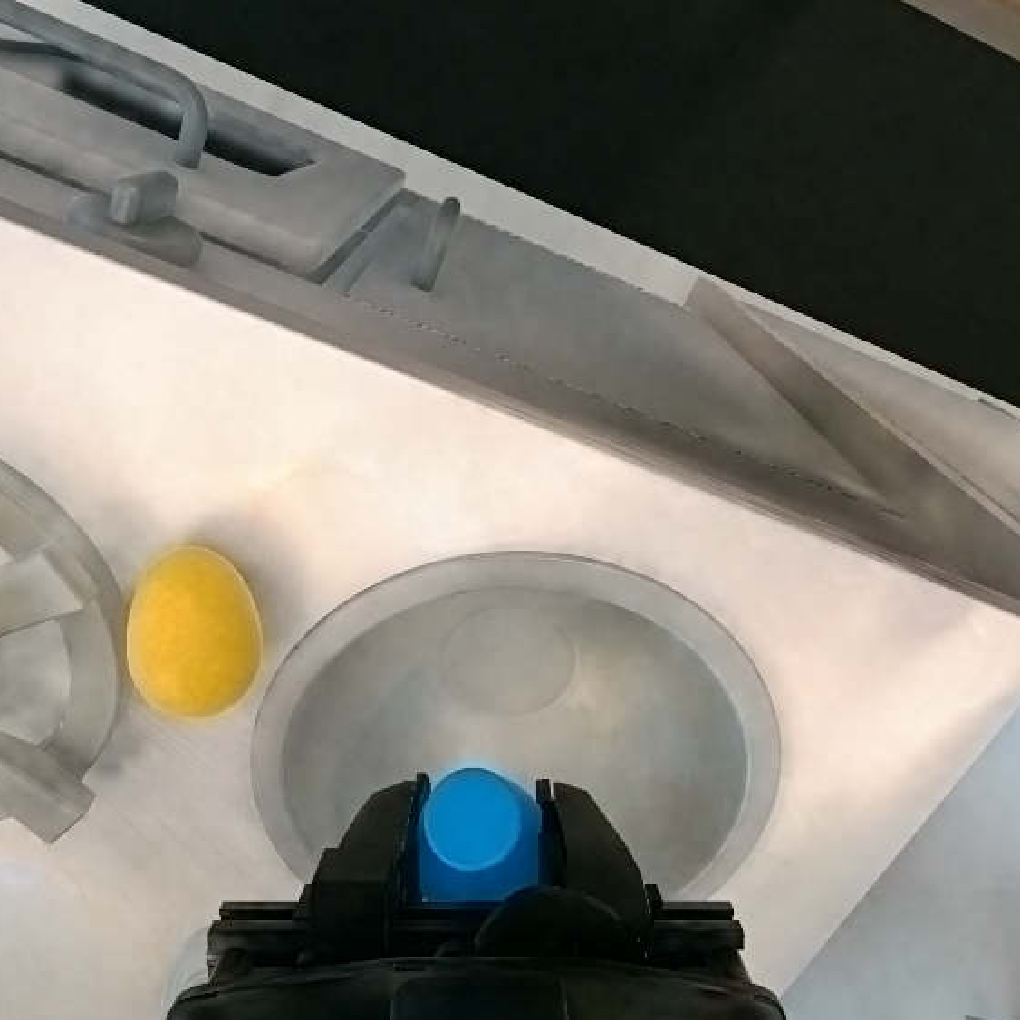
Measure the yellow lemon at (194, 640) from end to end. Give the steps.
Actual size ≈ 4.2 cm
Edges: (194, 547), (194, 719)
Apparent size = 719 - 547 = 172 px
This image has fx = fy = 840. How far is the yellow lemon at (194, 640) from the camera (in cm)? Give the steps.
Depth = focal length · actual size / apparent size = 840 · 4.2 / 172 = 20.5 cm
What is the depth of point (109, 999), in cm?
29.7
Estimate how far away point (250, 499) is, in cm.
21.9
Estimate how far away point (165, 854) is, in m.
0.269
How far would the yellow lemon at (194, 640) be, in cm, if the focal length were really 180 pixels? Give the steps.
Depth = focal length · actual size / apparent size = 180 · 4.2 / 172 = 4.4 cm
